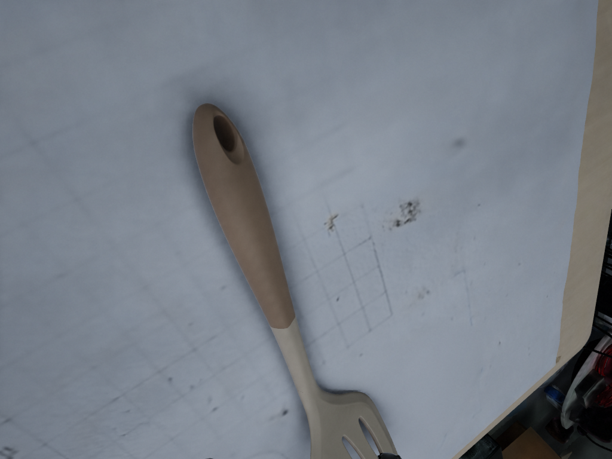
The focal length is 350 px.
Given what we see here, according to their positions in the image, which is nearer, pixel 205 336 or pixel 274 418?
pixel 205 336

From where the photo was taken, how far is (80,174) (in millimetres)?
135

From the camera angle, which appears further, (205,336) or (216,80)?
(205,336)

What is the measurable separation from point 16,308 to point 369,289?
18.2cm

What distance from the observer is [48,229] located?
137 millimetres

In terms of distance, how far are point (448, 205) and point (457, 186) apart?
14 millimetres

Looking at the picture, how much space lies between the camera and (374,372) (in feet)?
0.882

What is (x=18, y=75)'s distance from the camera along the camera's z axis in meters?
0.117

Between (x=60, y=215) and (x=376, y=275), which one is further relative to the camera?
(x=376, y=275)

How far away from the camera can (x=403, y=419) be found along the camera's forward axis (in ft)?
1.035

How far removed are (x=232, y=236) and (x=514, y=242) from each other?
0.245 m

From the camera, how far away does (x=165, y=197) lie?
15.2 cm

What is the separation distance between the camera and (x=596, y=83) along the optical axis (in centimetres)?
29.6

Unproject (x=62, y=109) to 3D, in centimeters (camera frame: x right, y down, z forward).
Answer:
(-8.6, -4.2, 12.5)

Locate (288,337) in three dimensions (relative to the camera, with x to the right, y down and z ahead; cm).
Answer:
(-1.0, 5.9, 19.4)

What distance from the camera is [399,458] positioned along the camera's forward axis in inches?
3.27

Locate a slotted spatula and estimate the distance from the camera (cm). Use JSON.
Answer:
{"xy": [212, 125], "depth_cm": 13.2}

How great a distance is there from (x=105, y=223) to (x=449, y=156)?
192 millimetres
